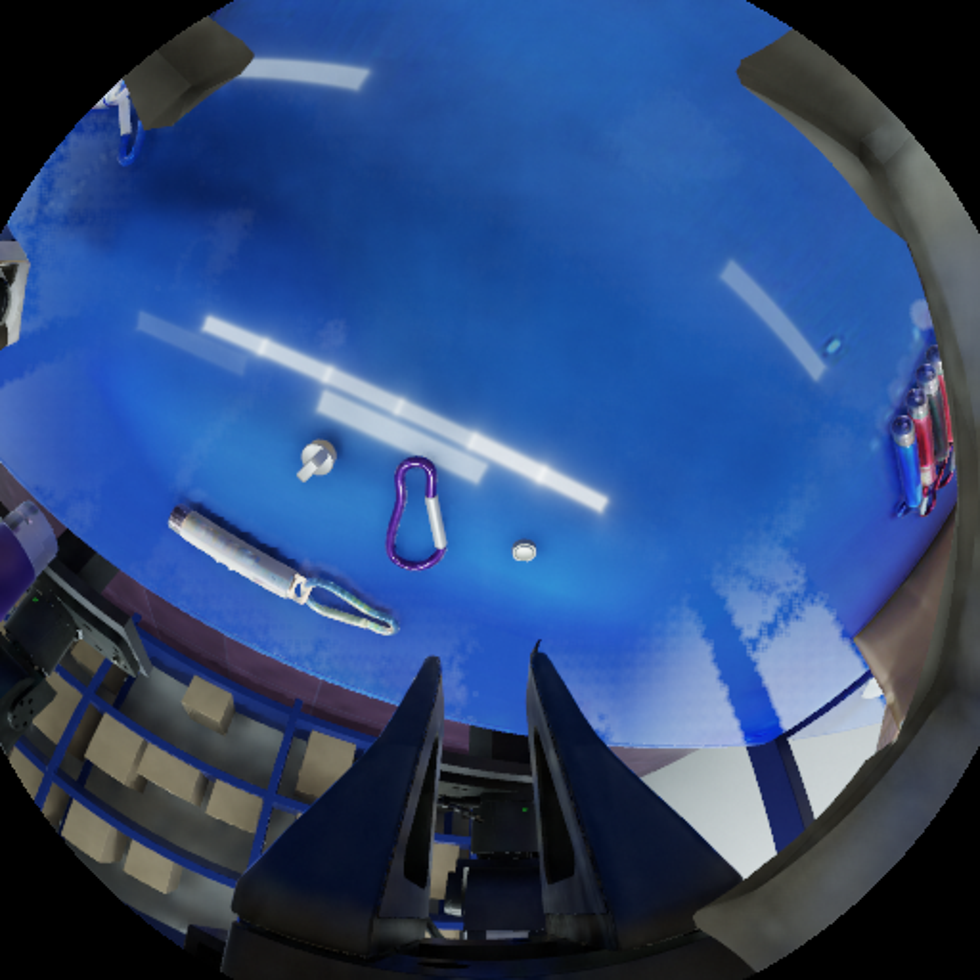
remaining end effector advance to the purple carabiner clip at (400, 481) = 1.7 in
remaining end effector advance to the spot at (655, 288) = 1.6 in
remaining end effector advance to the silver end cap at (318, 460) = 1.4 in
remaining end effector advance to the spot at (890, 391) = 1.5 in
remaining end effector advance to the white keychain flashlight at (280, 580) = 1.6 in
remaining end effector advance to the spot at (477, 458) = 1.8 in
hand lateral shift for the silver end cap at (318, 460) = Left: 1.9 in
